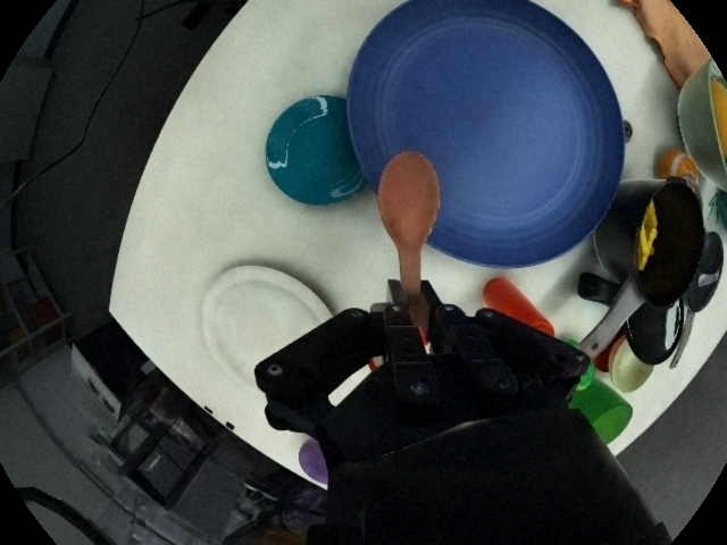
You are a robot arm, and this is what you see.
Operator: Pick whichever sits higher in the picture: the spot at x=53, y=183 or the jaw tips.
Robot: the spot at x=53, y=183
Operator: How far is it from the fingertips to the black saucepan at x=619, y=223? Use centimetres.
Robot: 19.6 centimeters
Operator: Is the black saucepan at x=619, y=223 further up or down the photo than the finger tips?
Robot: up
